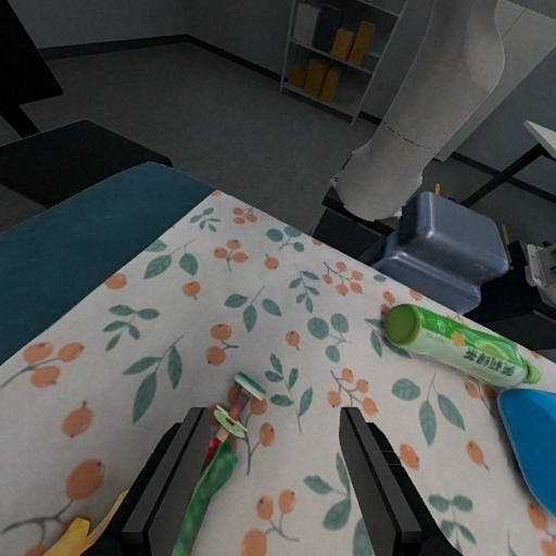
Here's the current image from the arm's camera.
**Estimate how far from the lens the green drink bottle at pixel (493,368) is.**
23 cm.

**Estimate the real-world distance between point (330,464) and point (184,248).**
35 cm.

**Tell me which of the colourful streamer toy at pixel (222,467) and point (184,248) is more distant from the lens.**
Point (184,248).

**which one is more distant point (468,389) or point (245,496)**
Point (468,389).

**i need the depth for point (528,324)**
40 cm.

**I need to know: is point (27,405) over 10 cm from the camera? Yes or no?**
Yes.

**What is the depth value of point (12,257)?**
23 cm.

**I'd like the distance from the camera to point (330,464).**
20 cm.

